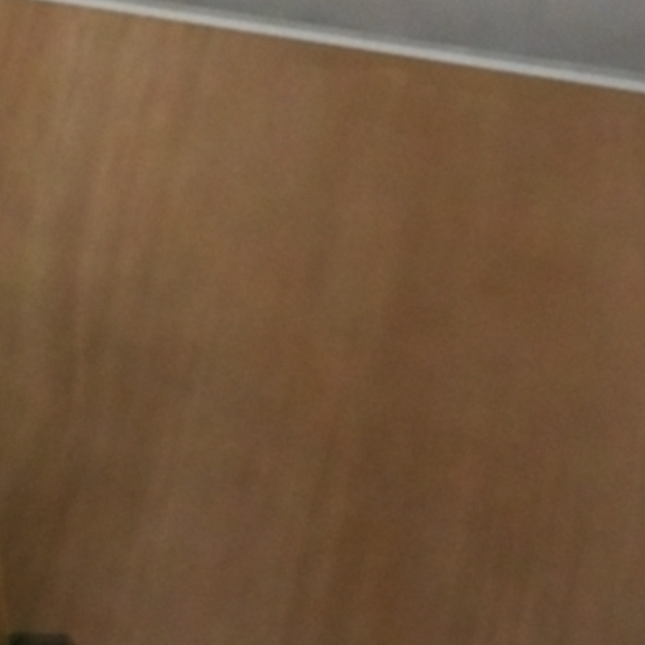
* **the spot at pixel (x=101, y=228) camera depth:** 25.2 cm
* **the spot at pixel (x=309, y=624) z-depth:** 23.1 cm
* **sensor-to-spot at pixel (x=632, y=309) distance:** 24.2 cm
* **depth to the spot at pixel (x=609, y=499):** 23.4 cm
* **the spot at pixel (x=223, y=476) / the spot at pixel (x=632, y=309) distance:** 8.3 cm
* **the spot at pixel (x=103, y=60) depth from viewpoint:** 26.2 cm
